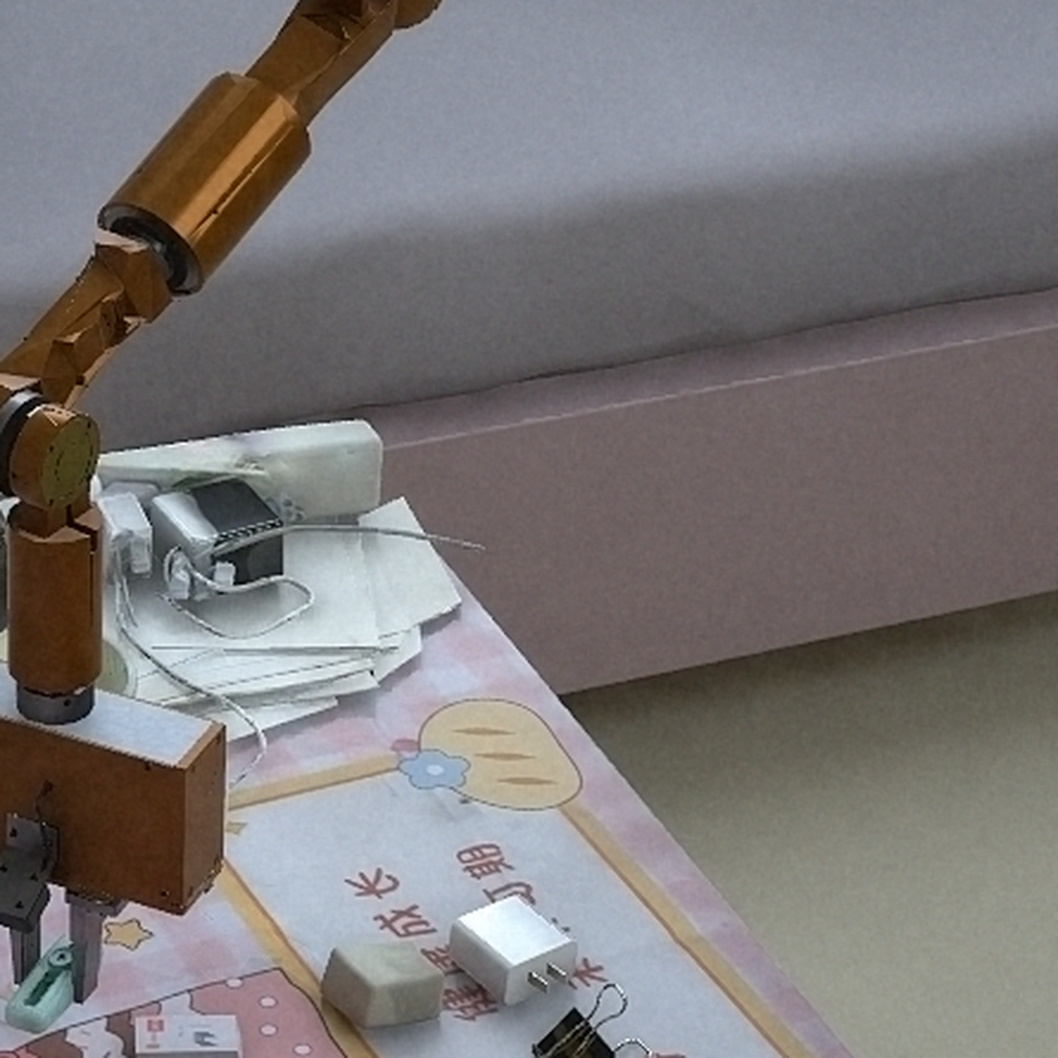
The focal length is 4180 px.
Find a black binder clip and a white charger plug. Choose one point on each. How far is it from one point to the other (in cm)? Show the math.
Black binder clip: at (574, 1047), depth ≈ 204.4 cm
White charger plug: at (521, 956), depth ≈ 208.5 cm
Gap in the image plane ≈ 4.7 cm
Depth gap = 208.5 − 204.4 = 4.1 cm
Straight-line distance = √(gap in the image plane² + depth gap²) = √(4.7² + 4.1²) = 6.2 cm
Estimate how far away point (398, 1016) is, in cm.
206.6
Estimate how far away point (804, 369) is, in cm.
337.5
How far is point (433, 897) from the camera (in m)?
2.168
